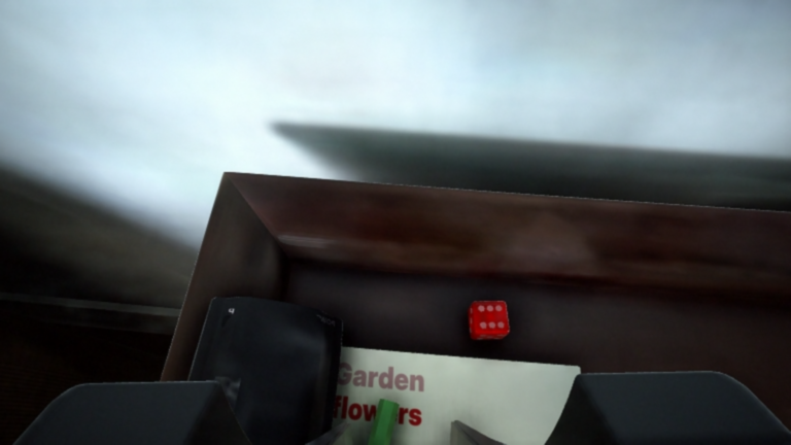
[request] does the gripper need to shift right to line up with the small red die
[reply] Yes.
[request] the spot at [596, 304] less than 14cm from the end effector fingertips
[reply] Yes.
[request] I need the distance from the fingertips to the green pencil.
[reply] 1.0cm.
[request] What's the spacing between the jaw tips and the spot at [302, 210]?
[reply] 9.7cm.
